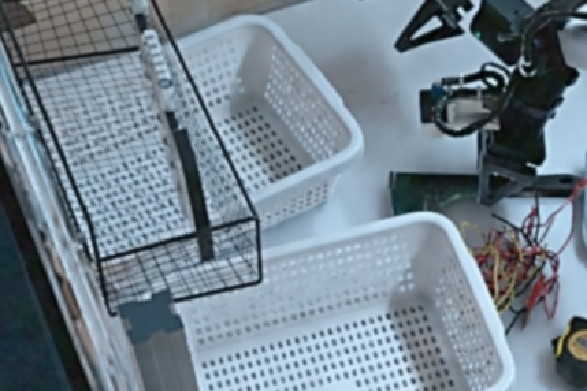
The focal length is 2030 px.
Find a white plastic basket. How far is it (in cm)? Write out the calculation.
Location: (316, 177)
Edges: (237, 16), (321, 206)
Size in the image = √((321 - 237)² + (206 - 16)²) = 208 px
Real size ≈ 25.1 cm
Depth = focal length · real size / size in the image = 2030 · 25.1 / 208 = 245.0 cm
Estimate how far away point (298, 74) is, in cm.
232.4
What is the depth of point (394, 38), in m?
2.493
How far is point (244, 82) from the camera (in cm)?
240.5
